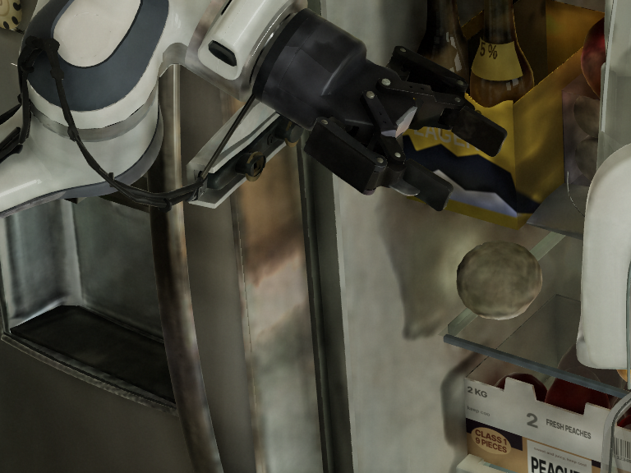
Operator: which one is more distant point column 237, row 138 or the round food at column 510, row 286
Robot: Comparing how far point column 237, row 138 and the round food at column 510, row 286 are from the camera, the farther is the round food at column 510, row 286.
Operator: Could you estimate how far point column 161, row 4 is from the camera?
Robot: Measured from the camera, point column 161, row 4 is 2.10 m away.
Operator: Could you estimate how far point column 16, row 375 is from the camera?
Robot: The camera is separated from point column 16, row 375 by 3.03 m.
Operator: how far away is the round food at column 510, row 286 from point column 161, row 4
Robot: Straight-line distance, point column 161, row 4 to the round food at column 510, row 286: 0.90 m.
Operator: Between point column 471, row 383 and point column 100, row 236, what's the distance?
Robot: The distance separating point column 471, row 383 and point column 100, row 236 is roughly 0.40 m.
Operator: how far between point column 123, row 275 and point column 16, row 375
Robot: As the crow flies, point column 123, row 275 to point column 16, row 375 is 0.16 m.
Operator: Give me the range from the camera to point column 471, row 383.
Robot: Point column 471, row 383 has a depth from the camera of 3.05 m.
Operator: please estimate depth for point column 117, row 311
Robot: The z-distance from the camera to point column 117, row 311 is 3.00 m.
